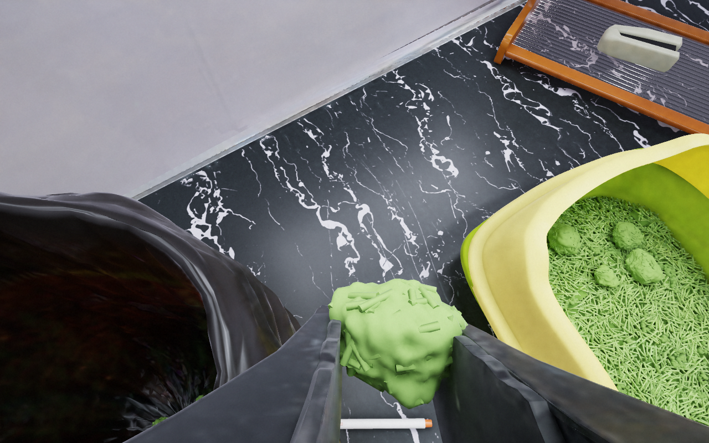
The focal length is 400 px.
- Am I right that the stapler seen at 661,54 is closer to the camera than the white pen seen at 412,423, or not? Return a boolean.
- False
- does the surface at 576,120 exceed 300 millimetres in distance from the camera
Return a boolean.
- True
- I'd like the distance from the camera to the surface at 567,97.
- 566 millimetres
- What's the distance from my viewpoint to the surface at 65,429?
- 345 millimetres
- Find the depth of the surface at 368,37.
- 563 millimetres
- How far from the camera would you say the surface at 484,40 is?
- 614 millimetres
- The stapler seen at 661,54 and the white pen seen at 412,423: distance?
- 572 millimetres
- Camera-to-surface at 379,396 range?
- 419 millimetres
